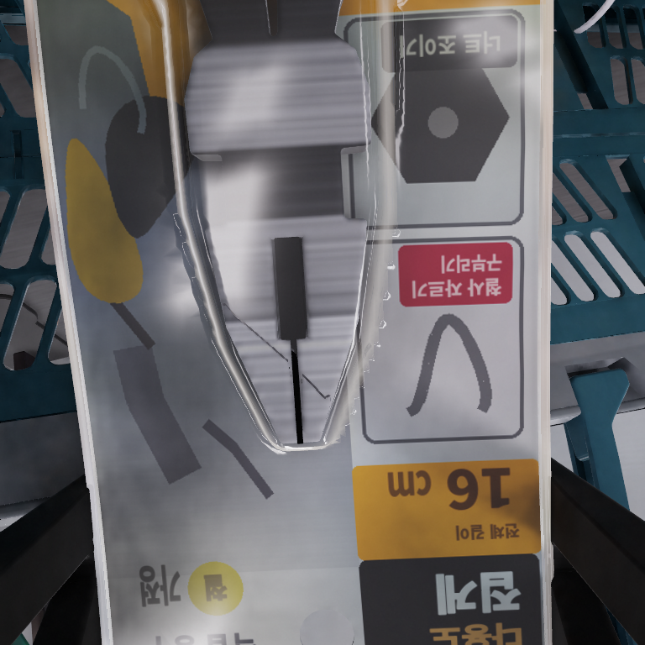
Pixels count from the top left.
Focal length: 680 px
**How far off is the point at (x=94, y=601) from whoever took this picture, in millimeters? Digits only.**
105

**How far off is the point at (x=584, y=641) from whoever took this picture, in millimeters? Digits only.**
97

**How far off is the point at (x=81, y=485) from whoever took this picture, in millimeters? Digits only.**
105

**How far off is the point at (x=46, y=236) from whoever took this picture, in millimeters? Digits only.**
153

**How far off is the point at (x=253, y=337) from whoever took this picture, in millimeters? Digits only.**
89

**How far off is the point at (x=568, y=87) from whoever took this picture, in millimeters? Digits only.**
212

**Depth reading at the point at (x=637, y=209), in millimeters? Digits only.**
203

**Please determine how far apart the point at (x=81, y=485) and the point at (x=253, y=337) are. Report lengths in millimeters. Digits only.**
40

